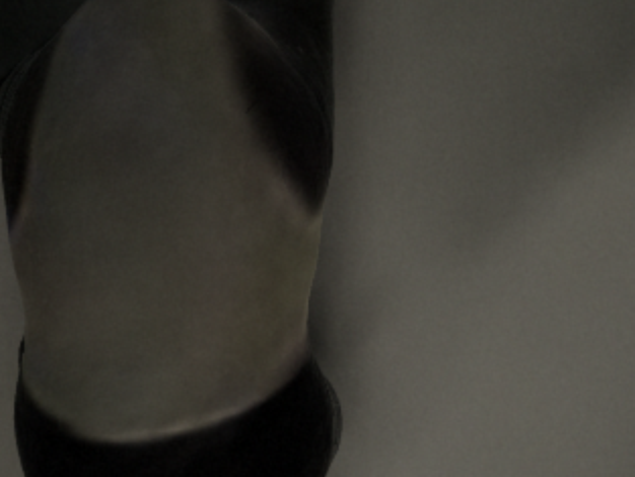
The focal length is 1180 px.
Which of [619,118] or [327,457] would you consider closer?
[327,457]

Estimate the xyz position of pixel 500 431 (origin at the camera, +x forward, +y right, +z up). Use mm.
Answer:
(158, 24, -25)

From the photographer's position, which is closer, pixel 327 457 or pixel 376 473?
pixel 327 457

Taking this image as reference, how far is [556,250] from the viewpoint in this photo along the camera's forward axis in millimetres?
153

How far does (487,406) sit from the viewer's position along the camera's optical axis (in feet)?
0.514

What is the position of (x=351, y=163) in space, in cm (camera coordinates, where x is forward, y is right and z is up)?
(14.9, 0.4, 0.9)

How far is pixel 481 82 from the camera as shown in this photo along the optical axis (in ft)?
0.485

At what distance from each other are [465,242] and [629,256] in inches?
0.84

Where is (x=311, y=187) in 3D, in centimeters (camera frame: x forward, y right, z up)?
(11.6, -0.1, 0.5)

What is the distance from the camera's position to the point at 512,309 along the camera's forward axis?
0.154m

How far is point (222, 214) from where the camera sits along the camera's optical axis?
108 mm

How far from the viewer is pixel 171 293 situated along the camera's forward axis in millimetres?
109

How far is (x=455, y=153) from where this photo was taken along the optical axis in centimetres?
14.9

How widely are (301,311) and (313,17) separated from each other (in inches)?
1.32

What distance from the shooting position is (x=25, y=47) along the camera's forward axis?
2.849 feet

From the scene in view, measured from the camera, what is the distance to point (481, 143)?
0.149 m

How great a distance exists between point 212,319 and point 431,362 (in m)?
0.051

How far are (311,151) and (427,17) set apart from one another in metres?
0.038

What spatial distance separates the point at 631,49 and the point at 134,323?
75 mm
